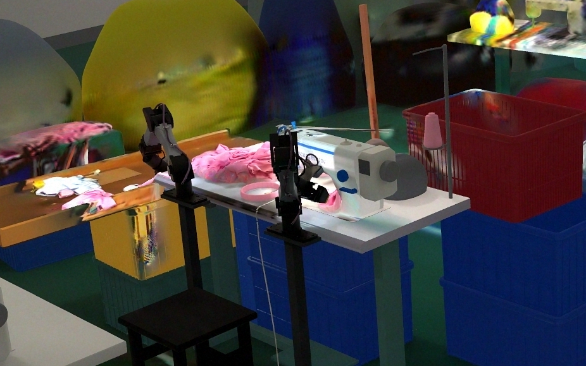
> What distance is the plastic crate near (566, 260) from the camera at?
about 4.43 m
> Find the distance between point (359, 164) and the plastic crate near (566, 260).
about 0.83 m
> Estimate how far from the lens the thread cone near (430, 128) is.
about 4.37 m
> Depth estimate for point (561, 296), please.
about 4.46 m
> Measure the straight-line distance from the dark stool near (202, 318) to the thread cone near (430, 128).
about 1.05 m
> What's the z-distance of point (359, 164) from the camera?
about 4.31 m
